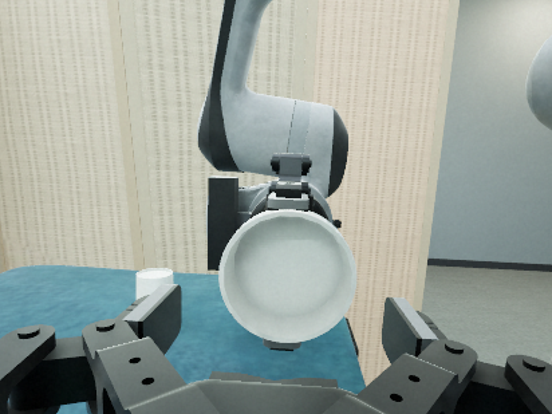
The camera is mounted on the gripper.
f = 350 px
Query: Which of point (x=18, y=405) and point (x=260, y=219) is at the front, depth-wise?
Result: Point (x=18, y=405).
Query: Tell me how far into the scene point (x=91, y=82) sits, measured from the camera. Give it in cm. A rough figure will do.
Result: Roughly 109 centimetres.
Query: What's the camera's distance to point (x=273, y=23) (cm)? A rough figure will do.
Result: Roughly 117 centimetres.
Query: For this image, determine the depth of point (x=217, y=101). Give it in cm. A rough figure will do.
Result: Roughly 39 centimetres.
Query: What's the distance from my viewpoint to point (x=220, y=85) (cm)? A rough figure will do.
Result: Roughly 38 centimetres.
